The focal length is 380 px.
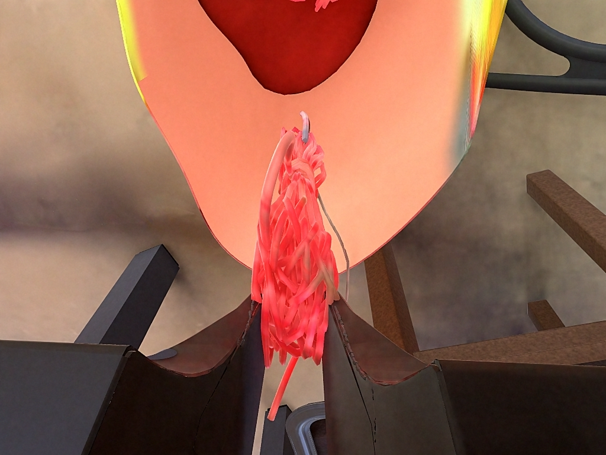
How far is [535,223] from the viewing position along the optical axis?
0.554 m

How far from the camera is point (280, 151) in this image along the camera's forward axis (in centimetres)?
9.7

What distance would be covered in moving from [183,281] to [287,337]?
57.7 centimetres

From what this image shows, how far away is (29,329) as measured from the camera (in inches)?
29.42

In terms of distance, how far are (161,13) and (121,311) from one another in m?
0.352

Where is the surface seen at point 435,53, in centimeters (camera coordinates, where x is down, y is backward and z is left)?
(-12.3, -26.8, -9.4)

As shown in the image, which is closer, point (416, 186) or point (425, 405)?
point (425, 405)

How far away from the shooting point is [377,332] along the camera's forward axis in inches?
3.65

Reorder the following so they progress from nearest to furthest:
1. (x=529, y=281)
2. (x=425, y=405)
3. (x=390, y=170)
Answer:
(x=425, y=405) < (x=390, y=170) < (x=529, y=281)

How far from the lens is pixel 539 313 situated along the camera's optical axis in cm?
61.0

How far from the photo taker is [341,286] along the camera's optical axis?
0.641 m

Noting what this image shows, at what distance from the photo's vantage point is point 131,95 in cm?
49.1

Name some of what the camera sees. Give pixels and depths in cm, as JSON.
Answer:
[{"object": "thin cord", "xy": [348, 265], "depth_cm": 24.0}]

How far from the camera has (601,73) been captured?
0.349 m

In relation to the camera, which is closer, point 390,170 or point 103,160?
point 390,170

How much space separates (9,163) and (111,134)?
0.172m

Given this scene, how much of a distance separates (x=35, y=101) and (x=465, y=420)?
2.049ft

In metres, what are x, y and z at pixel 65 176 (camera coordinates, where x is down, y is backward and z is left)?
(-0.075, -0.560, 0.350)
